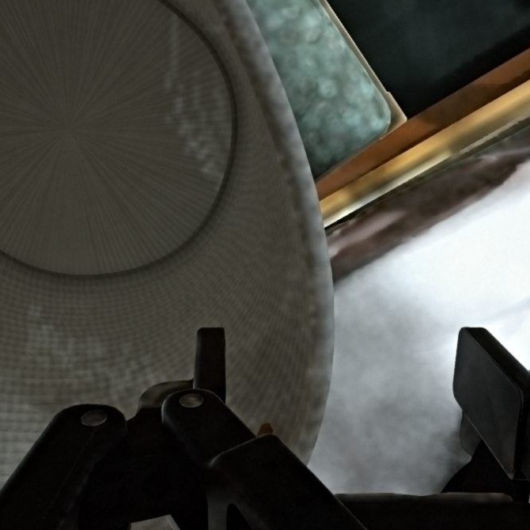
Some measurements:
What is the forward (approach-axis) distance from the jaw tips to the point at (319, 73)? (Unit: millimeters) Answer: 380 mm
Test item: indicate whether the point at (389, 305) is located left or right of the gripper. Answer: right
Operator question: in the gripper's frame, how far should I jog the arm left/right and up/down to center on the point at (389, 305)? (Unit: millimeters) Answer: 118 mm right, then 129 mm down
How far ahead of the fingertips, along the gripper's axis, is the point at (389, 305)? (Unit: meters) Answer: 0.359 m
